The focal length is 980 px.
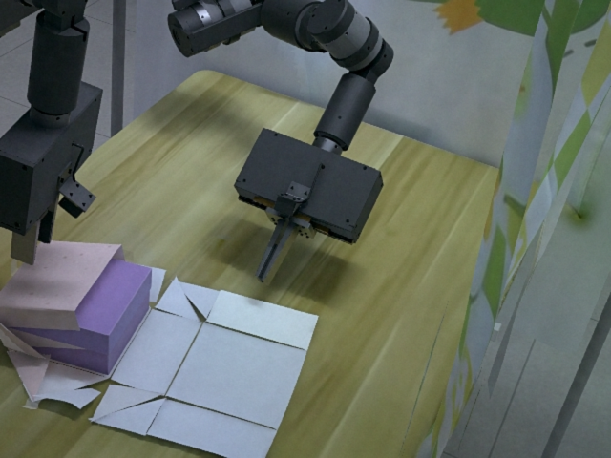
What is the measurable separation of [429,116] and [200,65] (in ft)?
1.30

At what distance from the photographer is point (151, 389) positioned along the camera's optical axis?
1.04 m

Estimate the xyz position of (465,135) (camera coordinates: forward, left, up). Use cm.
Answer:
(149.8, -24.4, 14.2)

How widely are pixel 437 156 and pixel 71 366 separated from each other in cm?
68.3

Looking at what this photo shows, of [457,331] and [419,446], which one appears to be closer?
[419,446]

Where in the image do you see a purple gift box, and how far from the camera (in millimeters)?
(70,357), 1041 millimeters

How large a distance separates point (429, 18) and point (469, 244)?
35.8 centimetres

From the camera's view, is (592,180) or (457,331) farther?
(592,180)

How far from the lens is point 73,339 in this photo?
1.02 meters

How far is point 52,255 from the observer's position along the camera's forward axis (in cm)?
108.6

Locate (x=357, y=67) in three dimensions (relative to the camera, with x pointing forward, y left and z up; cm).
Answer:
(119.9, -6.3, 19.7)

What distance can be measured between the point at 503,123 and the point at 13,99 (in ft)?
5.97

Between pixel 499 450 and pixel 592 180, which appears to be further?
pixel 499 450

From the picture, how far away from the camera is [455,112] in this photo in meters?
1.49

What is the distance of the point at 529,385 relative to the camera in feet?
7.20

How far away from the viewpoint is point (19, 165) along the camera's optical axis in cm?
87.8

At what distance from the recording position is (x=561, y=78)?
139.9 cm

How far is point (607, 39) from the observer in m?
1.01
